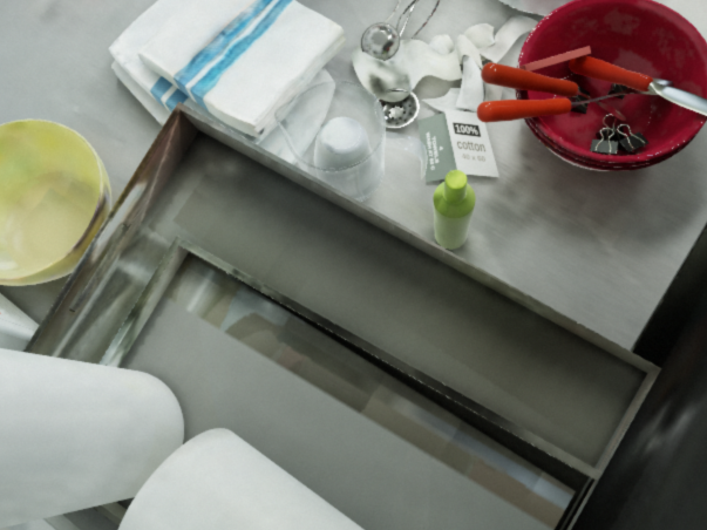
- Would you say the spot at pixel column 380, row 511 or the knife near column 689, row 102 is farther from the camera?
= knife near column 689, row 102
- which of the spot at pixel column 15, row 376 and the orange handled utensil near column 521, row 81 does the camera see from farther away
= orange handled utensil near column 521, row 81
- Between the spot at pixel column 530, row 158 and the spot at pixel column 223, row 473, which is at greater depth?
= spot at pixel column 530, row 158
- If I'm looking through this camera, how far away is the white towels near column 215, row 42 (mm)? Just the number.
= 667
- How far does the spot at pixel column 240, row 344 lie from the point of view of this shot (mm)? Just the number.
= 553
- depth of the spot at pixel column 699, row 165
Report lengths in mm. Just the number.
= 646
- The spot at pixel column 240, row 344 is how far from the white towels near column 215, row 42 (mm)? Just the number.
= 295
- Could you check if the spot at pixel column 55, row 197 is closer to the camera than 460mm? Answer yes or no.
= no
